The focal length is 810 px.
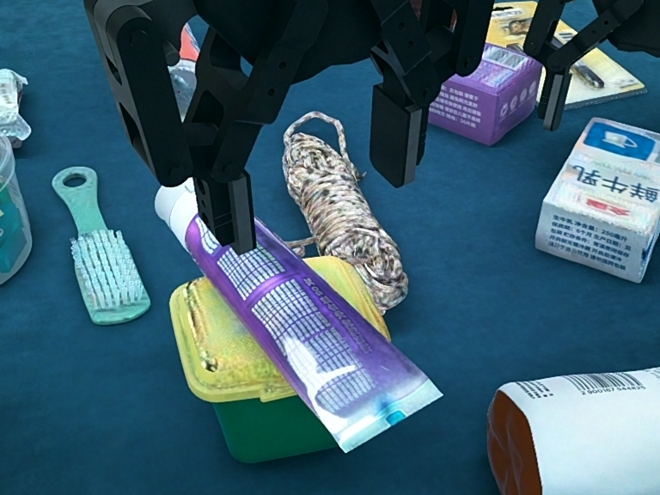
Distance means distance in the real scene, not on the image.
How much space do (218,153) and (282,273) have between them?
0.323ft

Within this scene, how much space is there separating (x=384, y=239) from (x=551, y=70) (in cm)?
17.2

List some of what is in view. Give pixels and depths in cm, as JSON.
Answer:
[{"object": "purple toothpaste tube", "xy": [346, 372], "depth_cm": 31.6}, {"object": "beige braided rope", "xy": [326, 170], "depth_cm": 51.6}, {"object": "green brush", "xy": [116, 300], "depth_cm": 46.8}]

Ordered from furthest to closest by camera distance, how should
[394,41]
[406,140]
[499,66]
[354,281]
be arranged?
[499,66] > [354,281] > [406,140] > [394,41]

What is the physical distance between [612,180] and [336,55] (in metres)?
0.296

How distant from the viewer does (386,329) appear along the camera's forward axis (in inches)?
14.33

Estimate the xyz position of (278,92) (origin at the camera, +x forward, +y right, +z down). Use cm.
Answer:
(24.8, -1.6, -4.7)

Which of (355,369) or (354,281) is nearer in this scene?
(355,369)

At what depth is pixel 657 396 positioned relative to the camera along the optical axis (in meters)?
0.343

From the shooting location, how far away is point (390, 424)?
12.08 inches

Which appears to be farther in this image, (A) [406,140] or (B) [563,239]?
(B) [563,239]

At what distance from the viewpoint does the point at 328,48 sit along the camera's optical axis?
0.840 feet

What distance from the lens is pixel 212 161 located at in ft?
0.848

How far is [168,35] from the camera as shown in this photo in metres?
0.229

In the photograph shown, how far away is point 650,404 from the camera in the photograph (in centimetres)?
33.9

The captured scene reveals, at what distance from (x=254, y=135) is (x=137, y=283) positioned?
234 millimetres

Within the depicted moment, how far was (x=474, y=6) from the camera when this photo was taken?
279mm

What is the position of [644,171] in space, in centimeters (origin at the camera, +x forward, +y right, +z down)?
(50.9, 19.7, -4.7)
